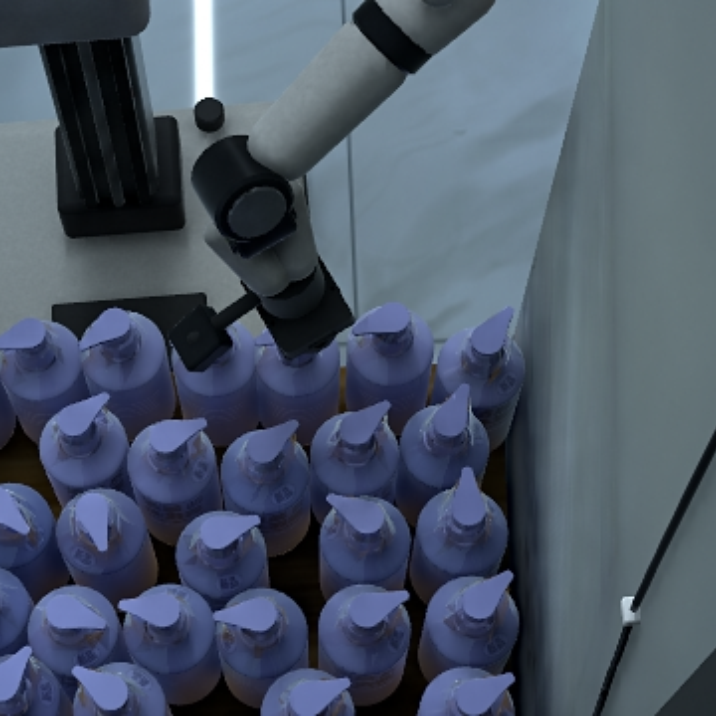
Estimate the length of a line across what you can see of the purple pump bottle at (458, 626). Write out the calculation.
True size: about 8.5 cm
Opposite edges: (422, 631), (518, 620)
Apparent size = sqrt((518 - 422)^2 + (631 - 620)^2) = 97 px
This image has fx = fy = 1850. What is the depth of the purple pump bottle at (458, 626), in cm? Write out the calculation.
Depth = focal length * true size / apparent size = 1850 * 8.5 / 97 = 162.1 cm
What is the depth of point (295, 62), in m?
2.714
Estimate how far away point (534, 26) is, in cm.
271.5
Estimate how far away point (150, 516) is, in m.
1.735
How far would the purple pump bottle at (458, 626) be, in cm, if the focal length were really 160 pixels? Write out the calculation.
Depth = focal length * true size / apparent size = 160 * 8.5 / 97 = 14.0 cm
